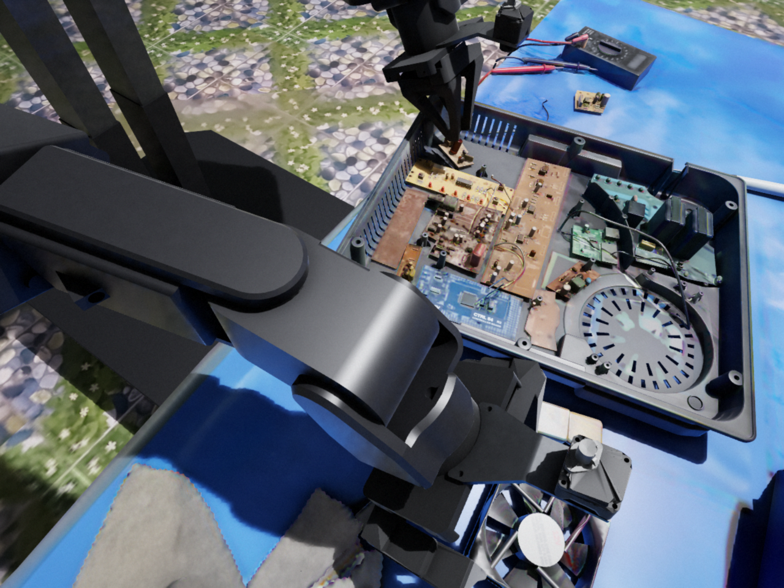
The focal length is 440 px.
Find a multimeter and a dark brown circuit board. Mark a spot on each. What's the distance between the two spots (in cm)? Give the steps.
Multimeter: pixel (625, 73), depth: about 61.6 cm
Dark brown circuit board: pixel (467, 245), depth: about 44.8 cm
Difference across the image: about 36.2 cm
Depth difference = 61.6 - 44.8 = 16.8 cm
Straight-line distance = sqrt(difference across the image^2 + depth difference^2) = sqrt(36.2^2 + 16.8^2) = 39.9 cm
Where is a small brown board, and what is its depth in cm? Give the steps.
Pixel: (537, 319)
Edges: (527, 318), (559, 321)
Size in the image = sqrt((559 - 527)^2 + (321 - 318)^2) = 32 px
Real size: about 3.0 cm
Distance = focal length * real size / size in the image = 440 * 3.0 / 32 = 41.2 cm
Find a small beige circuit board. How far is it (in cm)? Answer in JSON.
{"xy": [463, 160], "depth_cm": 50.9}
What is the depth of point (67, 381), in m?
1.09
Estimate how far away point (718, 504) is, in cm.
34.4
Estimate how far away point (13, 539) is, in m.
0.91
